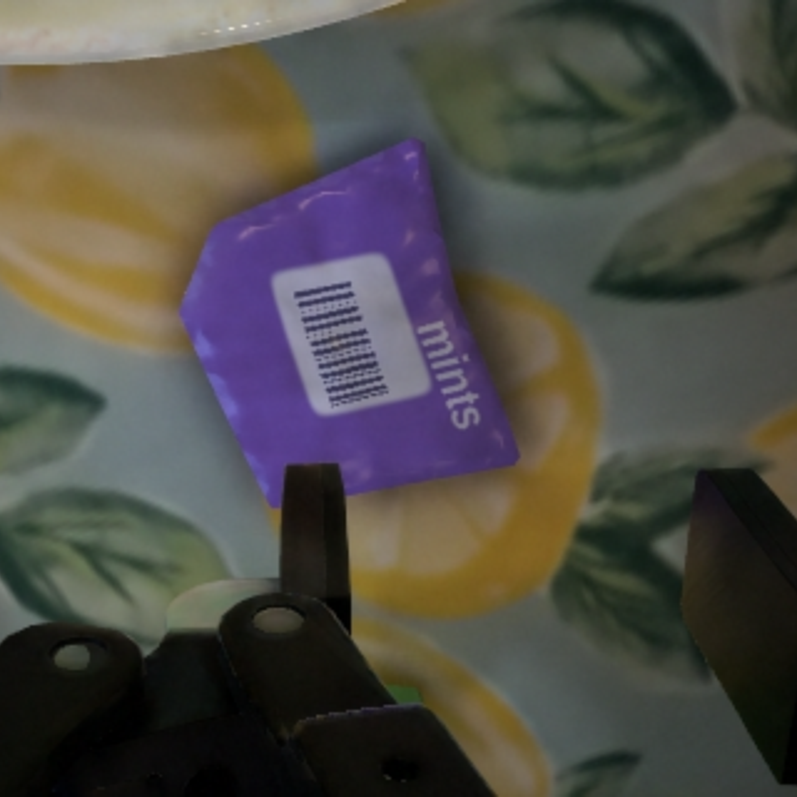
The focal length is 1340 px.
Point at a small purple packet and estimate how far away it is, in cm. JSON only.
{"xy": [359, 362], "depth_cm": 26.1}
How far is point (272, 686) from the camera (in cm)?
11.4
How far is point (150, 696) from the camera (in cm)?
12.3
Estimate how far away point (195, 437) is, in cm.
27.3
